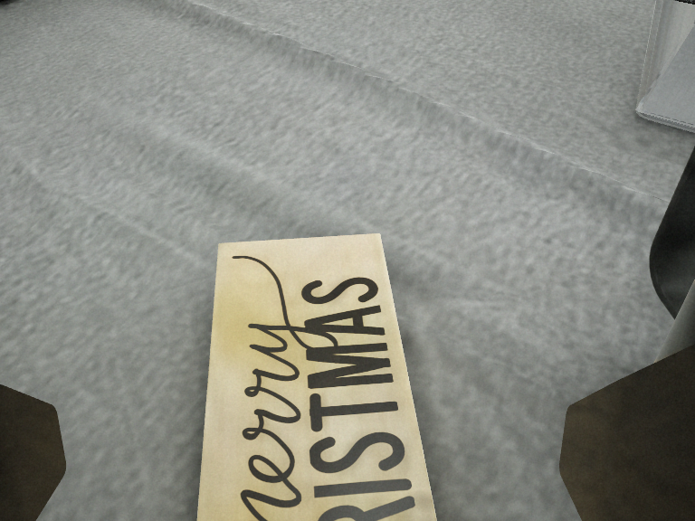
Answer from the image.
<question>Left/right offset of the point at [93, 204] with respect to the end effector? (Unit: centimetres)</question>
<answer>9.2 cm left.</answer>
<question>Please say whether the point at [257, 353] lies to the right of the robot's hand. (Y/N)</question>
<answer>N.</answer>
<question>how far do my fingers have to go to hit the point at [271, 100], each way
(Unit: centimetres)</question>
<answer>3.1 cm left; 2.3 cm up; 23.7 cm forward.</answer>
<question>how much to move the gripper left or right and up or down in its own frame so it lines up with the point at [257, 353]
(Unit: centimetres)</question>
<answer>1.8 cm left; 2.2 cm down.</answer>
